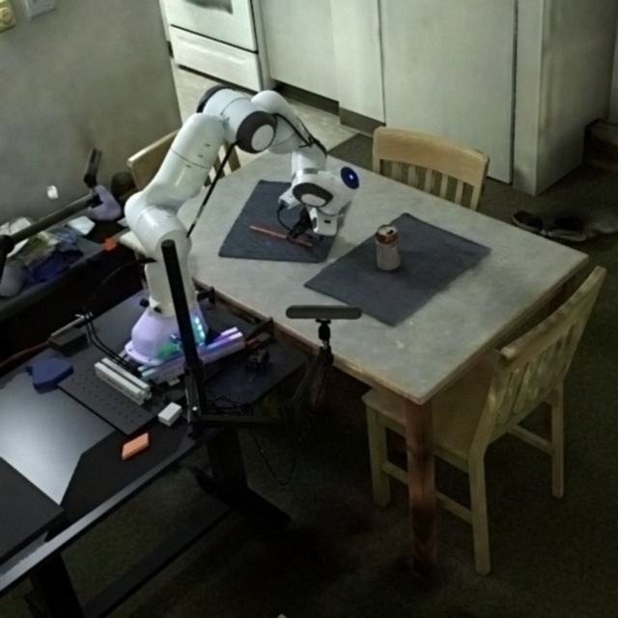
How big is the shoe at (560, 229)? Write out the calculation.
Actual size ≈ 14.7 cm
Opposite edges: (548, 231), (584, 227)
Size in pixels = √((584 − 548)² + (231 − 227)²) = 36 px
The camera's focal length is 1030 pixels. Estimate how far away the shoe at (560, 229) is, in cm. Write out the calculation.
Distance from the camera = focal length × actual size / size in pixels = 1030 × 14.7 / 36 = 420.6 cm
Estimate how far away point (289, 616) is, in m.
2.920
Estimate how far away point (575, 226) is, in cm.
418.8
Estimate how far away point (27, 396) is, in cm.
266.4
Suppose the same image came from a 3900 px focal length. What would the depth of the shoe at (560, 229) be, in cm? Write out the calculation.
Distance from the camera = focal length × actual size / size in pixels = 3900 × 14.7 / 36 = 1592.5 cm
